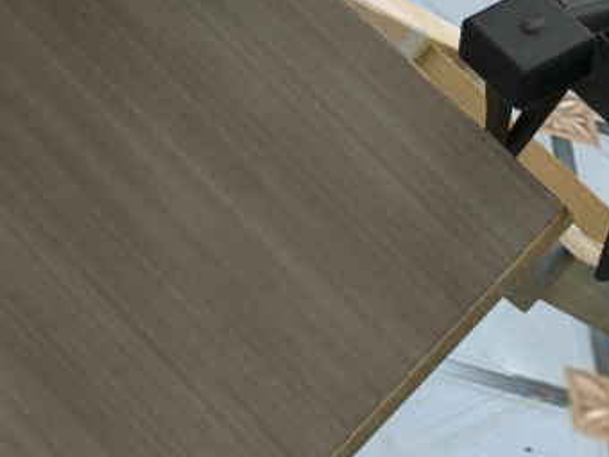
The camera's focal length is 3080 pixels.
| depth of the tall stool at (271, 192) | 132 centimeters |
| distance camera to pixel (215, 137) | 134 centimeters |
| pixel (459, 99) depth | 171 centimeters |
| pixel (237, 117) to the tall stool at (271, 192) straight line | 4 centimeters |
